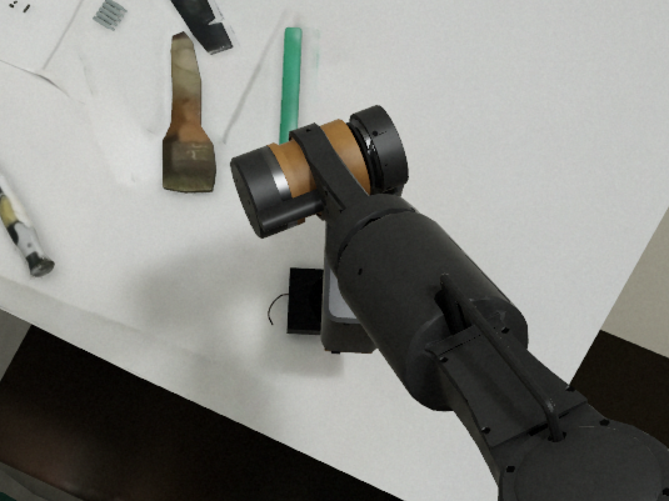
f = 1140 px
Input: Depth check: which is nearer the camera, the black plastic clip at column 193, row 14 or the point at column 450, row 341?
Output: the point at column 450, row 341
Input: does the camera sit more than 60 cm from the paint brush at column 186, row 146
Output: yes
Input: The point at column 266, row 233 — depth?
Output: 65.8 cm
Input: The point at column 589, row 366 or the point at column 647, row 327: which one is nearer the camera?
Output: the point at column 589, row 366
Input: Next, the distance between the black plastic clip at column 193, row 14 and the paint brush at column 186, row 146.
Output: 14.2 cm
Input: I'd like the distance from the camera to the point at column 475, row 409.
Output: 46.0 cm
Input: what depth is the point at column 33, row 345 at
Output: 136.5 cm
